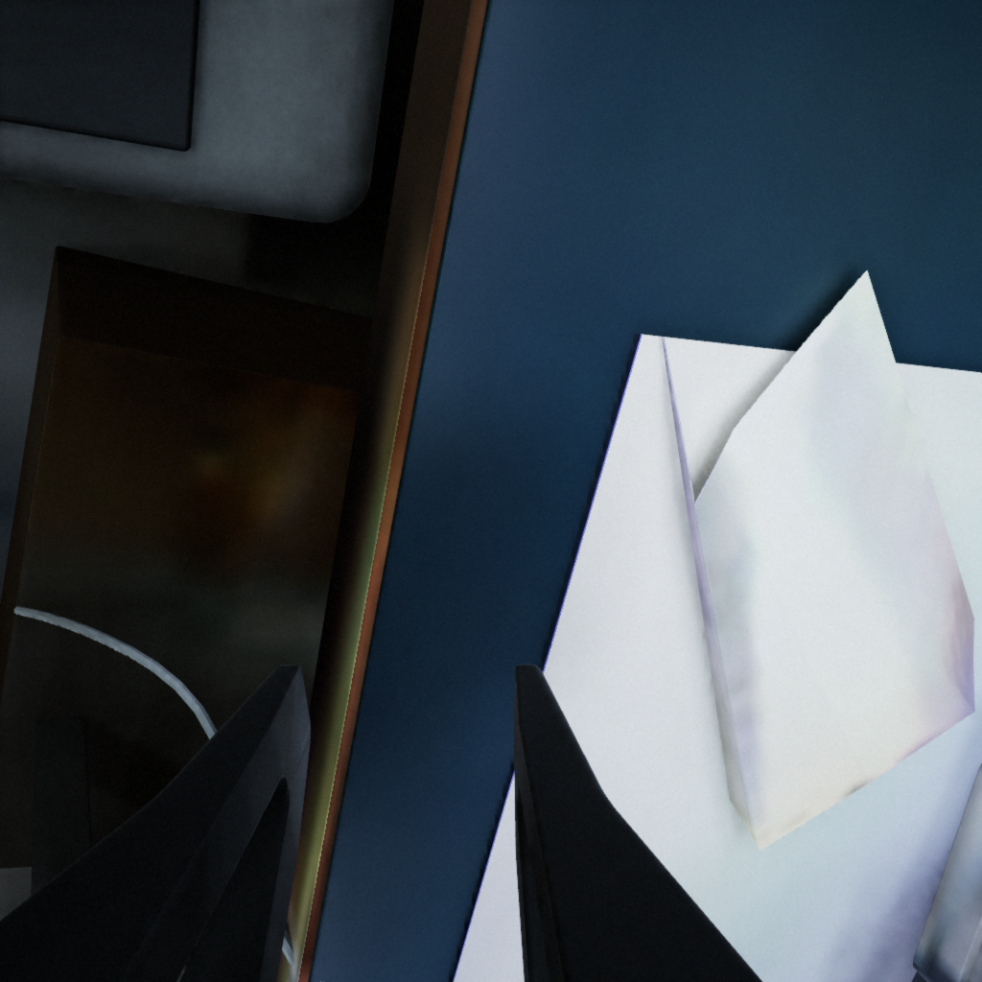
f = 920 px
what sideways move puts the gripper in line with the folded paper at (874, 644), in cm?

right: 11.6 cm

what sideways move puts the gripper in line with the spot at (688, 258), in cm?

right: 5.4 cm

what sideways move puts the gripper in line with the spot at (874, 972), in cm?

right: 16.1 cm

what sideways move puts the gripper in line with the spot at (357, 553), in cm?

left: 1.9 cm

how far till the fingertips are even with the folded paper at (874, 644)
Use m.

0.091 m

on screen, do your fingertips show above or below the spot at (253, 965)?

above

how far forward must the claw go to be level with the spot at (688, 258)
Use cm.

10.1 cm

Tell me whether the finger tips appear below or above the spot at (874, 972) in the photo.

above

